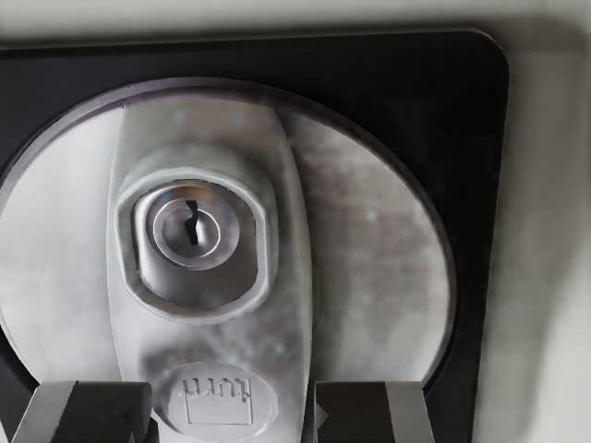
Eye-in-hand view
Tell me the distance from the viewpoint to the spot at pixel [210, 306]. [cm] 9.0 cm
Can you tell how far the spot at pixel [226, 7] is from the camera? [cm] 8.8 cm
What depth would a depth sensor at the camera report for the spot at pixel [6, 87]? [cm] 9.0 cm
